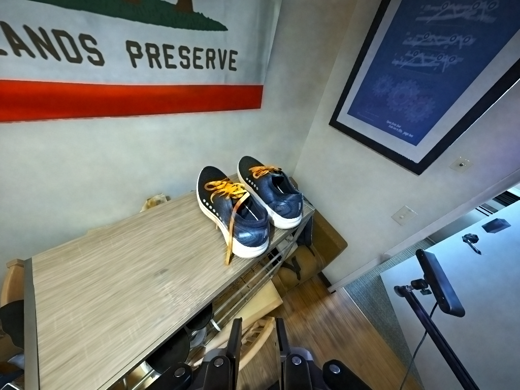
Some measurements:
**Question:** Must the end effector translate rightward to align with the navy sneaker @ (247, 237)?
**Answer:** No

**Question:** What left/right and up/down correction puts the point at (116, 377) dead ahead of the jaws? Answer in millimeters. Reply in plain English.
**Answer:** It needs 207 millimeters left and 140 millimeters down.

**Question:** Can you see if the metal shoe rack @ (78, 318) is left of the fingertips?
**Answer:** Yes

**Question:** Would the navy sneaker @ (247, 237) remain out ahead of the end effector after it moves 100 millimeters forward?
**Answer:** Yes

**Question:** What's the image-vertical offset of the navy sneaker @ (247, 237) from the gripper's line in the wrist camera? Answer in millimeters. Reply in plain English.
**Answer:** Move 49 millimeters up.

**Question:** What is the full left/right, up/down, forward/back move of the jaws toward the point at (176, 340)? Answer in millimeters. Reply in plain English.
**Answer:** 208 millimeters left, 215 millimeters down and 310 millimeters forward in the hand's frame.

